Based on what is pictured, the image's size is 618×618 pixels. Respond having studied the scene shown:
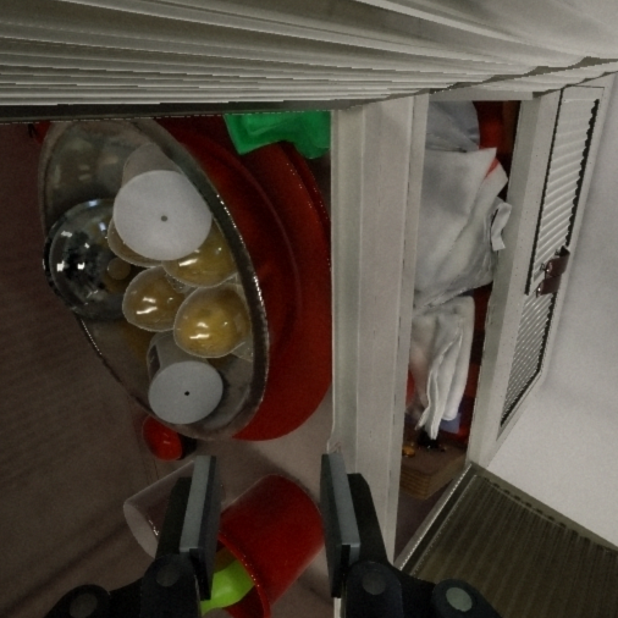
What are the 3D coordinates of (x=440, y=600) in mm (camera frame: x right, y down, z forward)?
(29, 64, 97)

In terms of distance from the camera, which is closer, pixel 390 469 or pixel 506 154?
pixel 390 469

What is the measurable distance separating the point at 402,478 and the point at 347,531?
0.363 m

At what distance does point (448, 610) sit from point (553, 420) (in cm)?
79.0

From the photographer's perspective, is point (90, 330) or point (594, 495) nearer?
point (90, 330)

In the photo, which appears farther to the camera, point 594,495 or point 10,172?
point 594,495

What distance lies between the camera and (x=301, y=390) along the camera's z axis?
0.286m

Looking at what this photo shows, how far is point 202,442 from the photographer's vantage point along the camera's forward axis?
456 millimetres

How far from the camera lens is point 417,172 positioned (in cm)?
23.9

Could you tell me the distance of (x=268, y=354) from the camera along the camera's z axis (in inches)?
8.15

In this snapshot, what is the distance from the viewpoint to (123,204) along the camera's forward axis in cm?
19.7

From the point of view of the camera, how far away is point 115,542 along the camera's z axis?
0.463 meters

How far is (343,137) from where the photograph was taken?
0.649 feet

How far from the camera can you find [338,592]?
116 mm

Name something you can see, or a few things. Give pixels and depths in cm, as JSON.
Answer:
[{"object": "white cloths", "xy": [440, 381], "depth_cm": 49.2}]

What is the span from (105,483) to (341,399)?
34.9 cm

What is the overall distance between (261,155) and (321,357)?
115 millimetres

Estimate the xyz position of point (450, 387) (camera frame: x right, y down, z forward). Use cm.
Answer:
(15.3, 8.7, 49.6)
